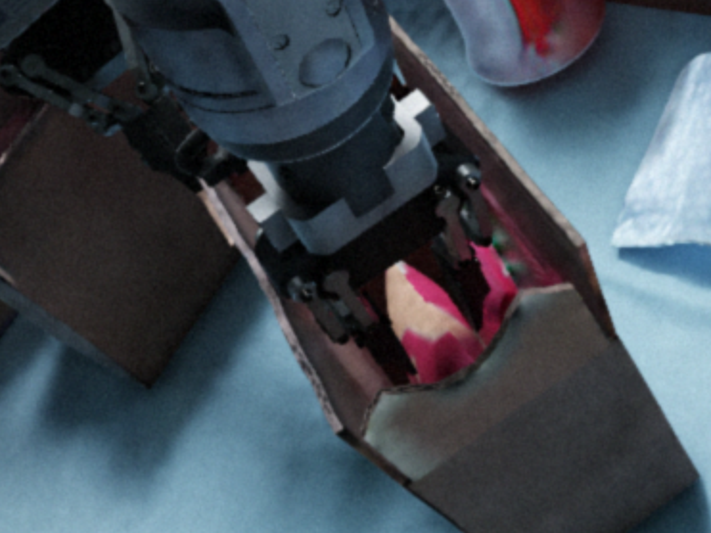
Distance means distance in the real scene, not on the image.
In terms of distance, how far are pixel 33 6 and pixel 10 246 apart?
207 millimetres

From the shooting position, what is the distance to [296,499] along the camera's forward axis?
2.234ft

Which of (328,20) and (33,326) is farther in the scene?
(33,326)

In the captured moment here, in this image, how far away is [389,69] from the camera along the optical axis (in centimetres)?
38.1

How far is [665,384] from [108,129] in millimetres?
312

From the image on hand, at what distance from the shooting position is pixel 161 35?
335 mm

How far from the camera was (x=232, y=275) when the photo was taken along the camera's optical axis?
0.815m

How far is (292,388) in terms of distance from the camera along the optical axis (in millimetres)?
730

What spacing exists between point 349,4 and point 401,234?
15.8 centimetres

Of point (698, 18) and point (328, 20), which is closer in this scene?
point (328, 20)

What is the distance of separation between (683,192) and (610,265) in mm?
61

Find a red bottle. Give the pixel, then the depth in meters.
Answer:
[522, 2], 0.714 meters

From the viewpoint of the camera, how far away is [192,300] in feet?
2.618

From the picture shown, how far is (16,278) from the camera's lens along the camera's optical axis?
701mm

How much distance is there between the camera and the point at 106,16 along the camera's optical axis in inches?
22.70

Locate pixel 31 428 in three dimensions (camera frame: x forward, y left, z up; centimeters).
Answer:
(83.2, 22.6, -11.4)

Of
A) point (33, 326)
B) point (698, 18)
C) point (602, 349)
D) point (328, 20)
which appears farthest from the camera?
point (33, 326)

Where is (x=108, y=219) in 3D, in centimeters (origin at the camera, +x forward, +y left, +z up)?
(73.4, 15.2, 2.9)
